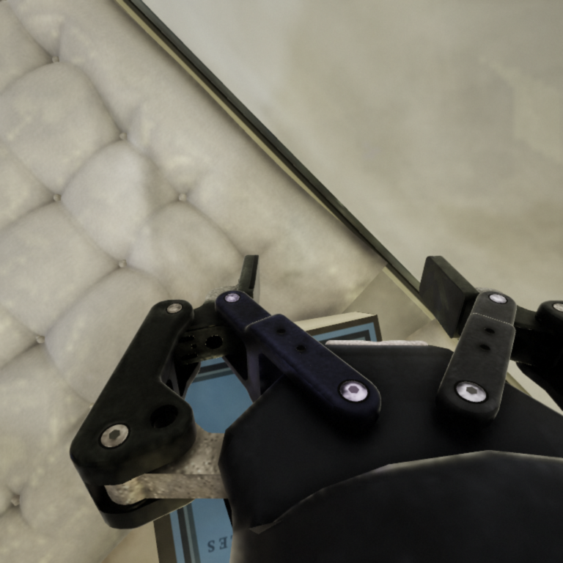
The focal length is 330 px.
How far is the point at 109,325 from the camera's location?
223 millimetres

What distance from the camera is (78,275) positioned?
23.0cm

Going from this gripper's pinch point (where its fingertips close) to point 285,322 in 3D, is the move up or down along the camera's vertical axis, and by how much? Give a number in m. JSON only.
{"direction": "down", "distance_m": 0.021}

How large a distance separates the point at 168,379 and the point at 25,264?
0.202 meters

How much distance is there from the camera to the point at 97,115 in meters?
0.246

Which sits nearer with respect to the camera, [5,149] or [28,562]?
[28,562]

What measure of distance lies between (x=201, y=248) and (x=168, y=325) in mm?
141

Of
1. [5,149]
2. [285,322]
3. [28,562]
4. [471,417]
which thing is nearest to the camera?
[471,417]

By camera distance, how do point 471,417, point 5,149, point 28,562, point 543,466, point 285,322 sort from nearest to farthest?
point 543,466, point 471,417, point 285,322, point 28,562, point 5,149

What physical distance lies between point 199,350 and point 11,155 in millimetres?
239

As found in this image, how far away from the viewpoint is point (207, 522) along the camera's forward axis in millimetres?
180

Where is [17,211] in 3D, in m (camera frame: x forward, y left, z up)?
(0.238, 0.190, 0.051)

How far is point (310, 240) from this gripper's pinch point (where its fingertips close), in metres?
0.070

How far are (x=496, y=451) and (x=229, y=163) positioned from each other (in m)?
0.238

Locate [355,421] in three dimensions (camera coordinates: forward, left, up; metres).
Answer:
(0.069, -0.016, -0.029)

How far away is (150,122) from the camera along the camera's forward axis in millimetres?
241

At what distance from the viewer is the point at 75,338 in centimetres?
22.4

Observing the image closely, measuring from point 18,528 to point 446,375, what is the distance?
0.281 metres

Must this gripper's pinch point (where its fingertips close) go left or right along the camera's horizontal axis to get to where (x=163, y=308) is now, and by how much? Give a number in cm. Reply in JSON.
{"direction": "left", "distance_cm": 6.8}

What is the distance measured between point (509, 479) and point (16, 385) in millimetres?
277

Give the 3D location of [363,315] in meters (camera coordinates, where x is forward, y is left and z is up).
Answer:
(0.209, -0.052, -0.022)

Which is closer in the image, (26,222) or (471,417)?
(471,417)

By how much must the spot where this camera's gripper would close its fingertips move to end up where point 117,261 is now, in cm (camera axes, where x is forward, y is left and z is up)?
(7.6, 15.1, 0.6)

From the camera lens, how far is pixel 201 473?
0.226 feet

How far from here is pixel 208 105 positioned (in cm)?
25.4

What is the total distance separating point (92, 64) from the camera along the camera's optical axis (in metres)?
0.244

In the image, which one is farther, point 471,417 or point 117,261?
point 117,261
